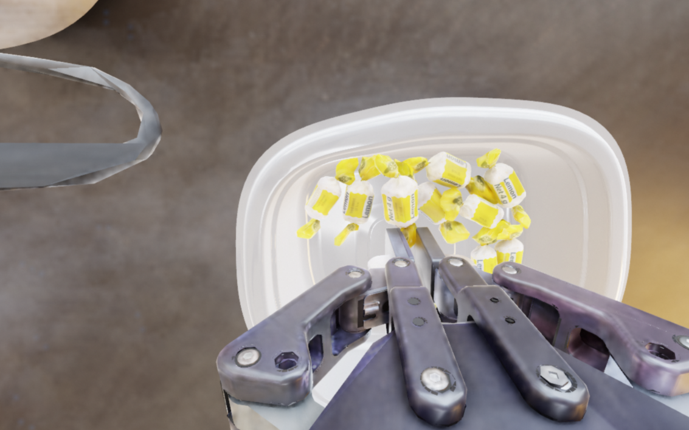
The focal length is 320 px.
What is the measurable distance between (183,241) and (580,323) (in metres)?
0.197

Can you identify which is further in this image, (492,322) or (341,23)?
(341,23)

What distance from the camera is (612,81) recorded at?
6.51 inches

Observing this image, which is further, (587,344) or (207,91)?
(207,91)

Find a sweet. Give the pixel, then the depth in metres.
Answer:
(393, 201), 0.148 metres

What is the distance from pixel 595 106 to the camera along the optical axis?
0.556 ft

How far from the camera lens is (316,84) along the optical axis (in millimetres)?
168

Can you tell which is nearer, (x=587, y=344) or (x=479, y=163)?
(x=587, y=344)

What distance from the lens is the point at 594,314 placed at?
0.094 meters

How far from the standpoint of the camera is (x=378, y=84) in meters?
0.167

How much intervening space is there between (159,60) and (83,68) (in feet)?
0.388

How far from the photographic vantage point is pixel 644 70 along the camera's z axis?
0.536 ft

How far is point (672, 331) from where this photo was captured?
0.276ft

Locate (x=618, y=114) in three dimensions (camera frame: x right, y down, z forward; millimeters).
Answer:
(149, -55, 171)

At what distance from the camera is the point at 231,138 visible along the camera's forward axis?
0.177 metres

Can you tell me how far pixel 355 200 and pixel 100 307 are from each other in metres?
0.181

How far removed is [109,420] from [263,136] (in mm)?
244

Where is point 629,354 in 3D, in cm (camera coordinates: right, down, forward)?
(7.3, 3.6, 8.1)
